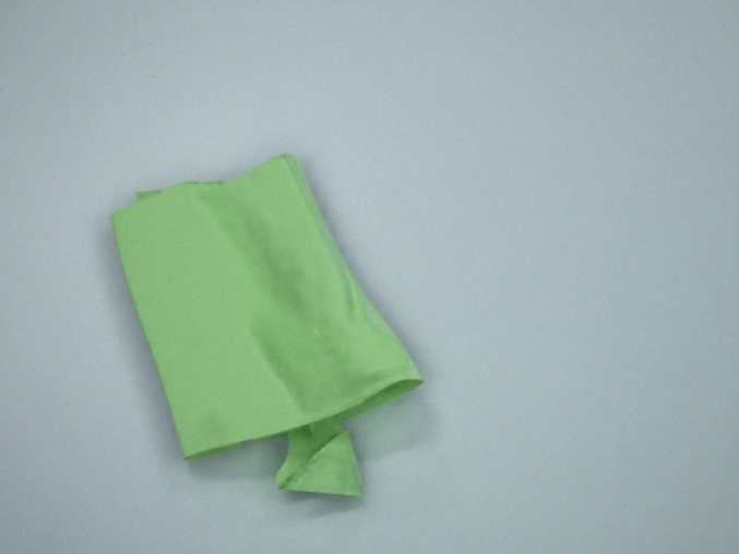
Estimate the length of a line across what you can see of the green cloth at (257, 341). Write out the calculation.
True size ≈ 7.3 cm
Edges: (158, 373), (373, 304)
Apparent size = √((373 − 158)² + (373 − 304)²) = 226 px
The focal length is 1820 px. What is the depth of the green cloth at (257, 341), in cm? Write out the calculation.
Depth = focal length × true size ÷ apparent size = 1820 × 7.3 ÷ 226 = 58.8 cm
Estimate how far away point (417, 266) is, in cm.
61.6
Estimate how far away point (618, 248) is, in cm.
62.4
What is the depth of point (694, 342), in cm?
60.8
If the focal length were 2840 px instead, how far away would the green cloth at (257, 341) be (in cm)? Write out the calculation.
Depth = focal length × true size ÷ apparent size = 2840 × 7.3 ÷ 226 = 91.7 cm
